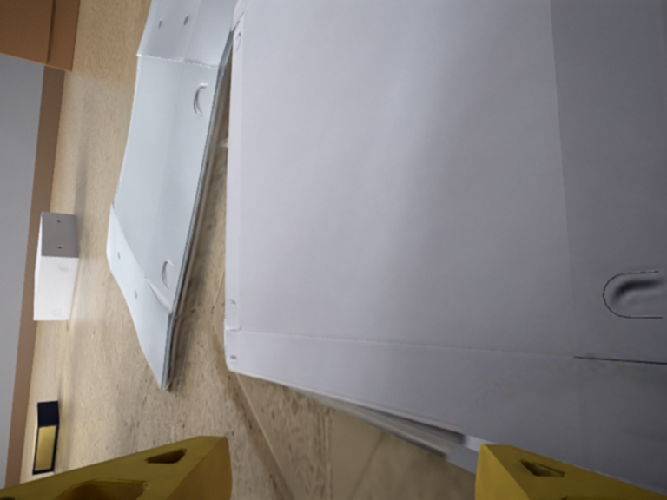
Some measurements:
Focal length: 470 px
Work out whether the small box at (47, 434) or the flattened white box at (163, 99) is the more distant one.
the small box

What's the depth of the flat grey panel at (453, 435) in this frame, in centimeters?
14.3 cm

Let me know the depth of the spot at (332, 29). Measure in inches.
8.2 in

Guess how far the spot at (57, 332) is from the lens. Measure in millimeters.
1483 mm

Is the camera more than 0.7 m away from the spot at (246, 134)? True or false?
false

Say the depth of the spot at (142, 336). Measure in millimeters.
464 mm

